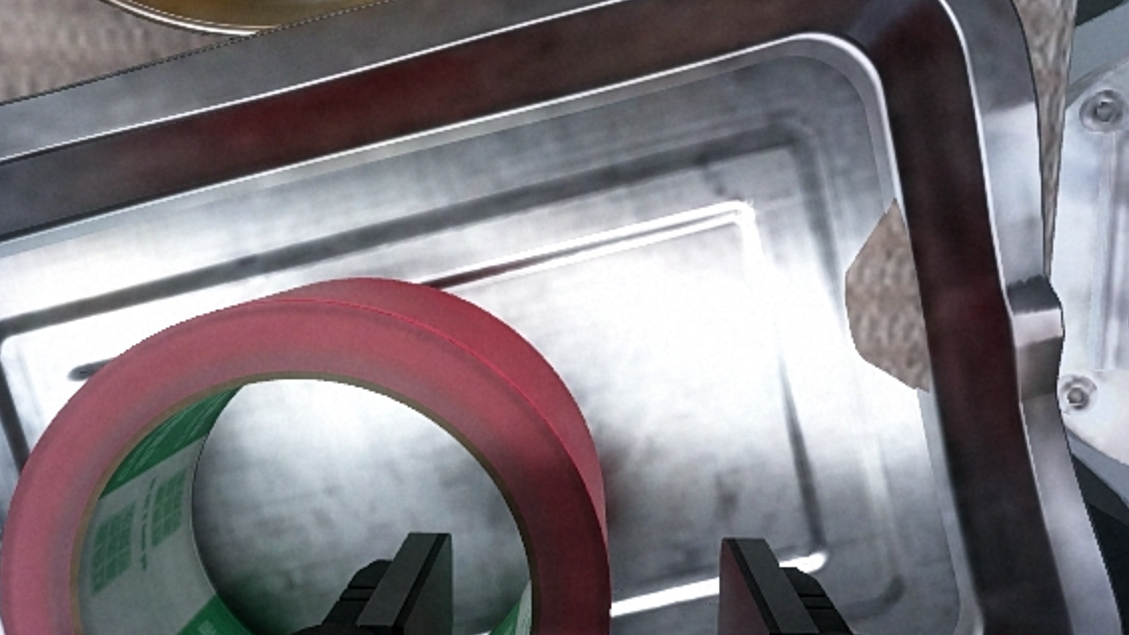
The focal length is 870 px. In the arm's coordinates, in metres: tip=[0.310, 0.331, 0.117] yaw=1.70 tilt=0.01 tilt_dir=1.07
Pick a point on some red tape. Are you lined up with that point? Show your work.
Red tape: pixel (118, 546)
Spot straight below the gripper: (584, 515)
Error right in the picture ≈ -0.084 m
Error up in the picture ≈ 0.004 m
Picture right, in the arm's axes = (cos(yaw), sin(yaw)) = (cos(1.70), sin(1.70)) = (-0.129, 0.992)
Picture up, in the arm's axes = (-sin(yaw), cos(yaw)) = (-0.992, -0.129)
Move = error right × picture right + error up × picture up = -0.084 × (-0.129, 0.992) + 0.004 × (-0.992, -0.129) = (0.007, -0.084) m
New position = tip + move = (0.310, 0.331) + (0.007, -0.084) = (0.317, 0.247) m
Distance to move = √(0.007² + (-0.084)²) = 0.084 m
Lined up (within 0.02 m)? 0.084 ≥ 0.02, so no
